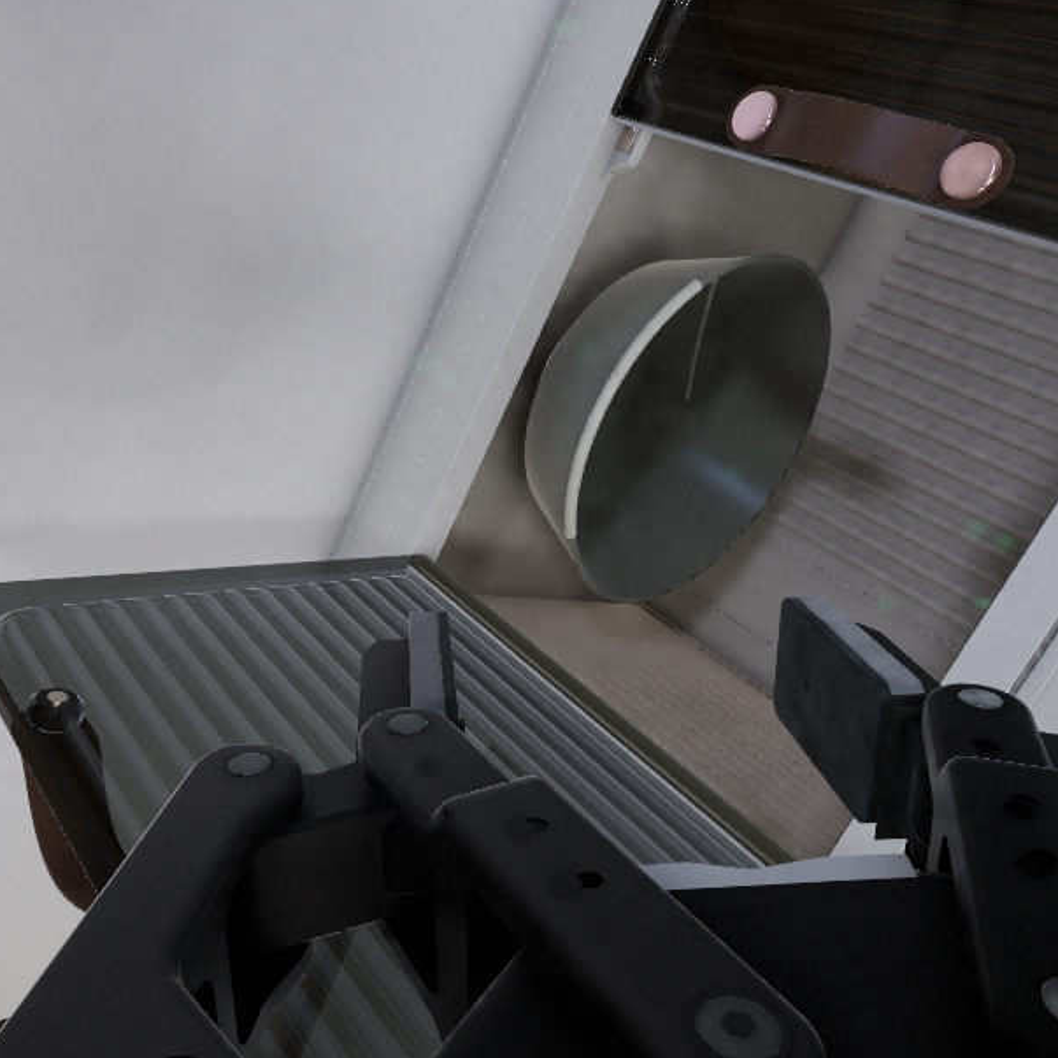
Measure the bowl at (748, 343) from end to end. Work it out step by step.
Actual size ≈ 16.3 cm
Endpoints: (567, 550), (788, 256)
Size in the image = √((788 − 567)² + (550 − 256)²) = 368 px
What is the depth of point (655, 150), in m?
0.451
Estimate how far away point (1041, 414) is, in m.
0.504
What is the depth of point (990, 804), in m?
0.092
